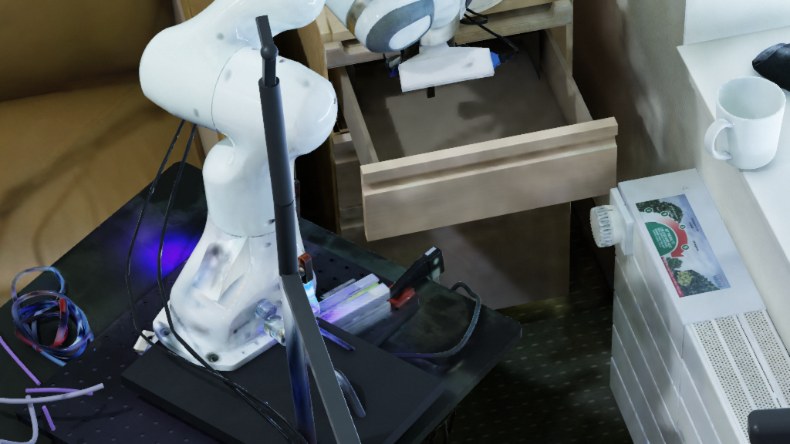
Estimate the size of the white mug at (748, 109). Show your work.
Physical size ≈ 12.6 cm
Edge pixels: (734, 167), (757, 77)
Size in pixels = √((757 − 734)² + (167 − 77)²) = 93 px
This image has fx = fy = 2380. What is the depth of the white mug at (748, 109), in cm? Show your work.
Depth = focal length × physical size / size in pixels = 2380 × 12.6 / 93 = 322.5 cm
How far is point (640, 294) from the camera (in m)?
3.454
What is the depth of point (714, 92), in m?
3.350
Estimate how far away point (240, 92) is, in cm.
276.8
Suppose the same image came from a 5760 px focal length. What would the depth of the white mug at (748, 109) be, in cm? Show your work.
Depth = focal length × physical size / size in pixels = 5760 × 12.6 / 93 = 780.4 cm
